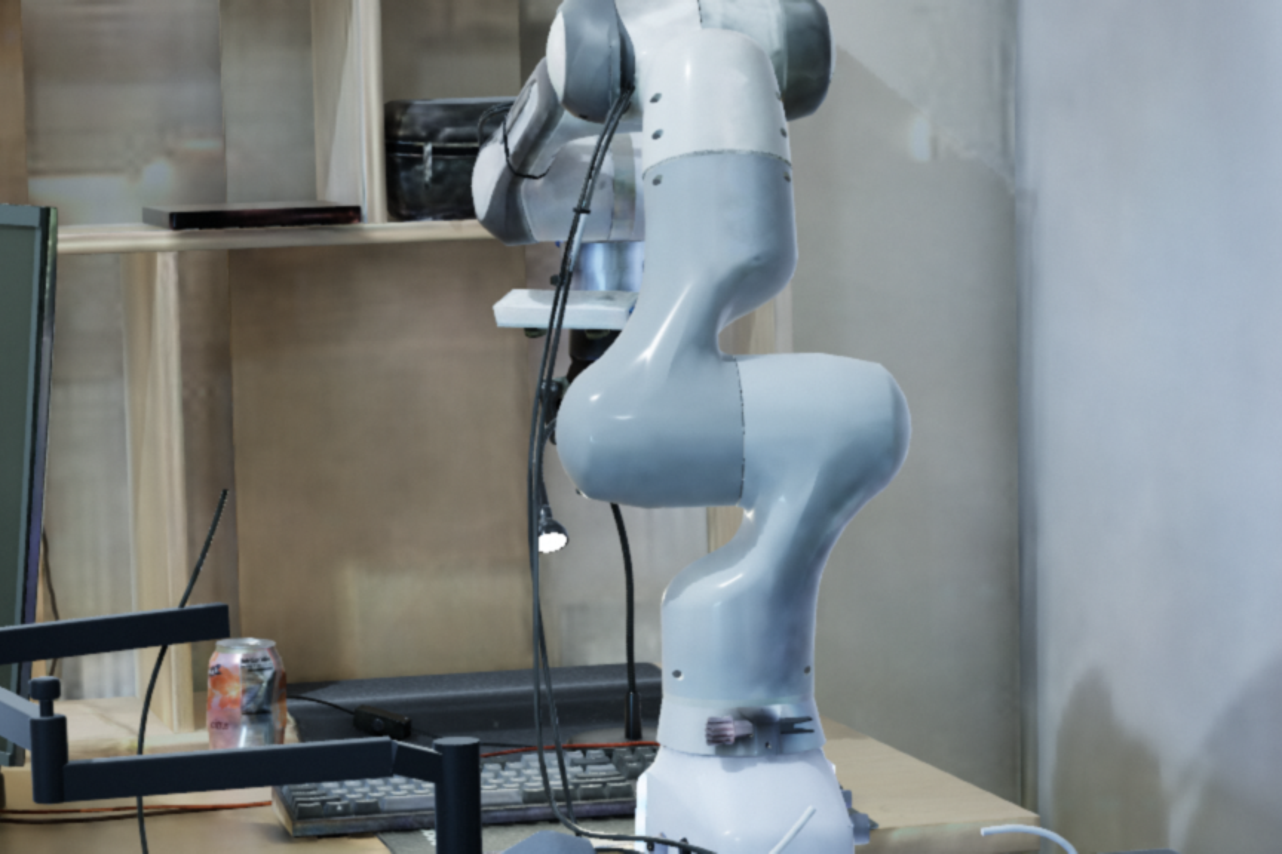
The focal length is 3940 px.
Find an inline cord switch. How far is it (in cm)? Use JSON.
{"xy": [401, 727], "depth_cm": 367.6}
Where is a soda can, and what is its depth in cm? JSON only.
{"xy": [255, 697], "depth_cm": 352.2}
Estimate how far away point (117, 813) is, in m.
3.39
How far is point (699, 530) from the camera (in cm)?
408.8
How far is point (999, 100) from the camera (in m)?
4.14
